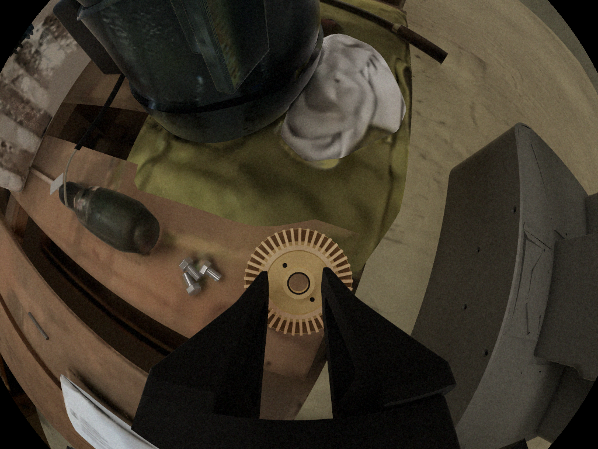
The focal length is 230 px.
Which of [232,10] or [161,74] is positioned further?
[161,74]

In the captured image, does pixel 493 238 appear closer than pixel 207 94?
No

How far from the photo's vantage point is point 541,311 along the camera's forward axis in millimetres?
161

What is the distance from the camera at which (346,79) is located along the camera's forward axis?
0.384 ft

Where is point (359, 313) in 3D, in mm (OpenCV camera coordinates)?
(19, 27, 66)

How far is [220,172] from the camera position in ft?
0.450

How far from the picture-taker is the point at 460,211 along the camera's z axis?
1.048ft

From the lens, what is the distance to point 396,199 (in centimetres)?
14.2

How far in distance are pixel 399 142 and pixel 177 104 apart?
0.144m

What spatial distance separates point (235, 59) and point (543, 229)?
1.196 ft

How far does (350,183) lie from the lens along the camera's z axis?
0.138m

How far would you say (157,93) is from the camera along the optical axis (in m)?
0.090

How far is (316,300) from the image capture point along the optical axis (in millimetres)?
122

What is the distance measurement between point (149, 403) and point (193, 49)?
108 millimetres

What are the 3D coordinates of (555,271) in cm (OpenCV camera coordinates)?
(34.7, 6.4, 16.8)

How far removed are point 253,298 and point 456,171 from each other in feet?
1.446

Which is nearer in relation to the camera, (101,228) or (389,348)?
(389,348)

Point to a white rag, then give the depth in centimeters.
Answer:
(343, 90), 11.6 centimeters
